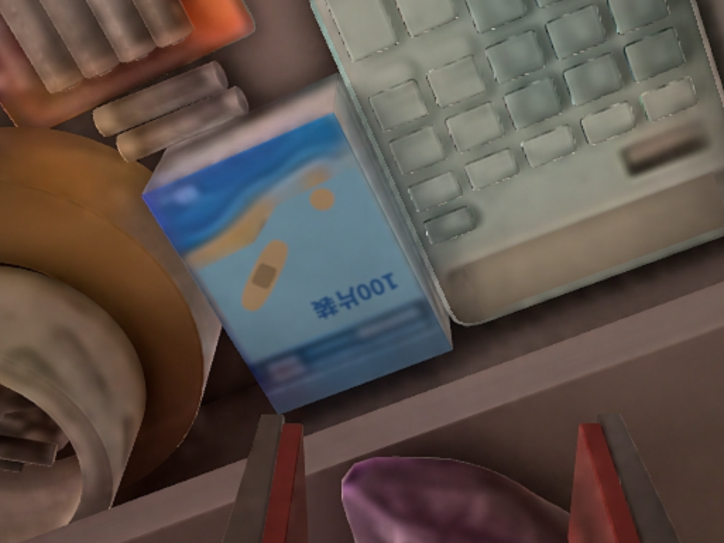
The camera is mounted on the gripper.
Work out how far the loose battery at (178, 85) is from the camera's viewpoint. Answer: 33 centimetres.
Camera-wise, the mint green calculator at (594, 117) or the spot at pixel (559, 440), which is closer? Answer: The spot at pixel (559, 440).
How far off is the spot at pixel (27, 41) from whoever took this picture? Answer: 32 centimetres.
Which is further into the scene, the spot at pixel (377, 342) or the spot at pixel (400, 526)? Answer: The spot at pixel (377, 342).
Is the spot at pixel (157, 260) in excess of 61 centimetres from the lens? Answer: No.
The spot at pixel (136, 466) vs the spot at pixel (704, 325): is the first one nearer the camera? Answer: No.
